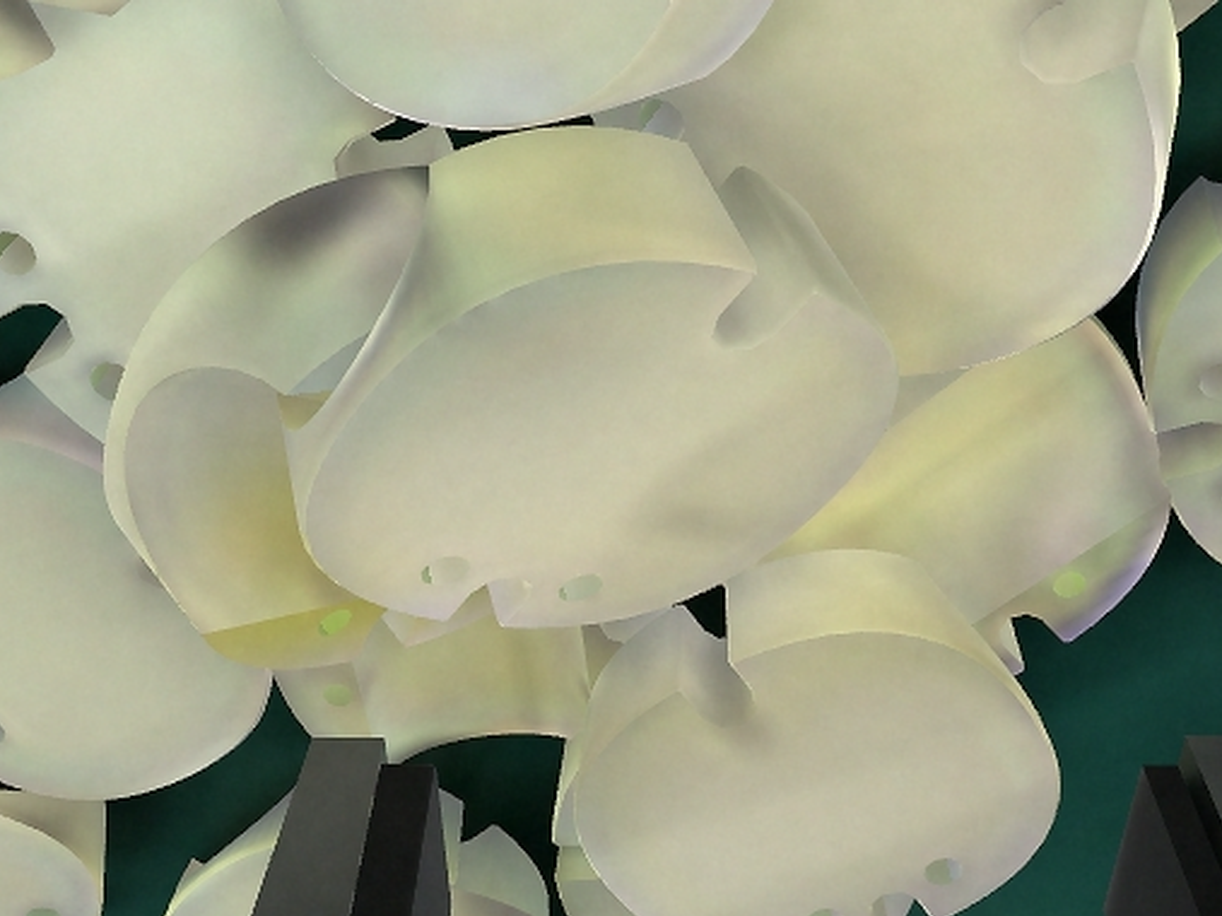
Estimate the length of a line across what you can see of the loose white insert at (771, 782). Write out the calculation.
Real size: about 2.7 cm
Edges: (597, 873), (1002, 662)
Size in pixels = sqrt((1002 - 597)^2 + (873 - 662)^2) = 457 px
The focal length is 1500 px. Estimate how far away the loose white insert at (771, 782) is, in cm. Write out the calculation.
Distance = focal length * real size / size in pixels = 1500 * 2.7 / 457 = 8.9 cm
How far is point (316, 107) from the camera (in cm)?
7.2
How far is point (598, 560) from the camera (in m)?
0.075
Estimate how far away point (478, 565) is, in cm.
7.1
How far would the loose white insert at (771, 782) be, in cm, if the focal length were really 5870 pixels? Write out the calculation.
Distance = focal length * real size / size in pixels = 5870 * 2.7 / 457 = 34.7 cm
